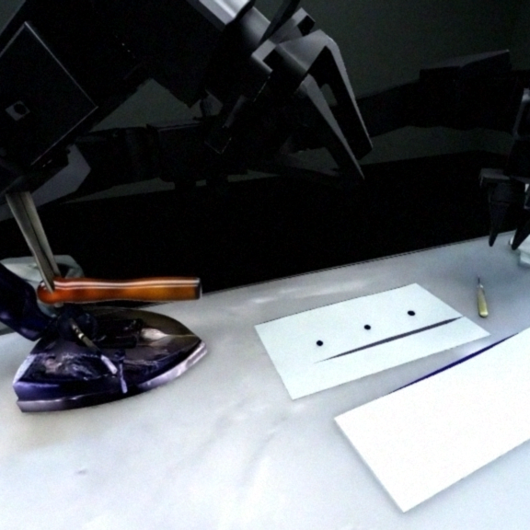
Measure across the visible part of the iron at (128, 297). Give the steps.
Real size ≈ 18.4 cm
Edge pixels: (40, 301), (201, 294)
Apparent size = √((201 - 40)² + (301 - 294)²) = 161 px
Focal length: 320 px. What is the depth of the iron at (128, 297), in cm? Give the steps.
Depth = focal length · real size / apparent size = 320 · 18.4 / 161 = 36.6 cm
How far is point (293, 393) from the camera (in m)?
0.37
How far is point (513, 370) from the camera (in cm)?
37.7
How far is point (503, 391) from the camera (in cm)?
35.4
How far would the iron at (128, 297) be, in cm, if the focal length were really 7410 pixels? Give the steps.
Depth = focal length · real size / apparent size = 7410 · 18.4 / 161 = 846.9 cm
